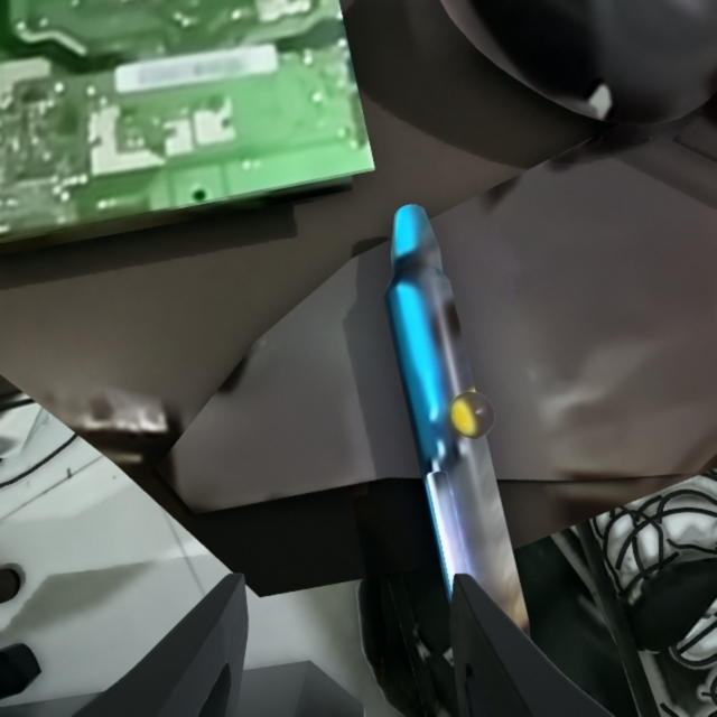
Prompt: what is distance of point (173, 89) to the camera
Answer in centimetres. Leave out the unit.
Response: 16.7

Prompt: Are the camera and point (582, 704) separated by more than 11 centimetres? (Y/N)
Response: N

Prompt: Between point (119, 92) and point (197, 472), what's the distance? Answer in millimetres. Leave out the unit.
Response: 121

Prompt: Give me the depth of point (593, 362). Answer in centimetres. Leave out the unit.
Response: 17.4

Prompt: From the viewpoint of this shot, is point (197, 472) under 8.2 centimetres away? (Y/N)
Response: N

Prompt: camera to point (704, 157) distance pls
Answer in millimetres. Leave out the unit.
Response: 190

